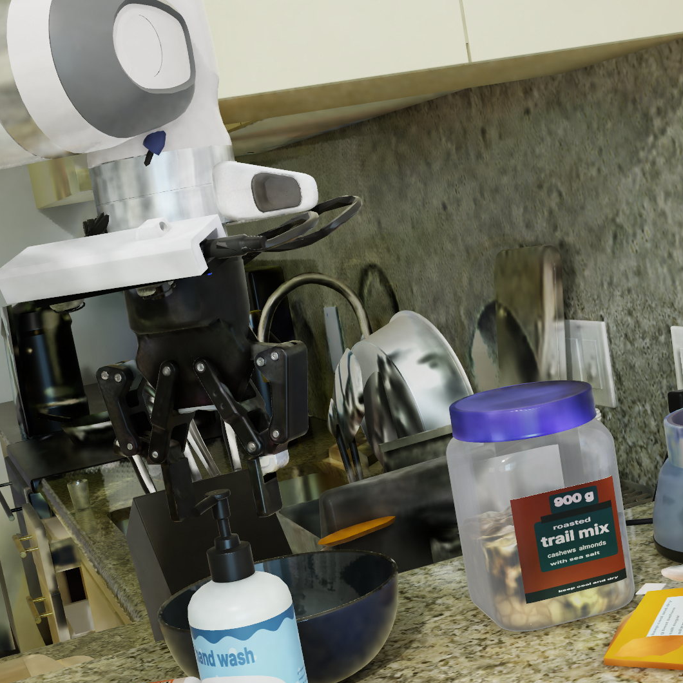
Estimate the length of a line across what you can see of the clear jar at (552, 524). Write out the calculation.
Actual span ~ 13.4 cm
Endpoints: (460, 538), (624, 514)
Apparent span = sqrt((624 - 460)**2 + (538 - 514)**2) = 166 px
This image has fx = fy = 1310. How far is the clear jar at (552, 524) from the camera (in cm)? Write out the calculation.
Depth = focal length * actual span / apparent span = 1310 * 13.4 / 166 = 105.7 cm
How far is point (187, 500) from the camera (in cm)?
83.7
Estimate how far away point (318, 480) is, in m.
2.390
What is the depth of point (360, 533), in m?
1.338
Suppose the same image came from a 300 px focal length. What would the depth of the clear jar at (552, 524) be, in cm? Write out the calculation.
Depth = focal length * actual span / apparent span = 300 * 13.4 / 166 = 24.2 cm
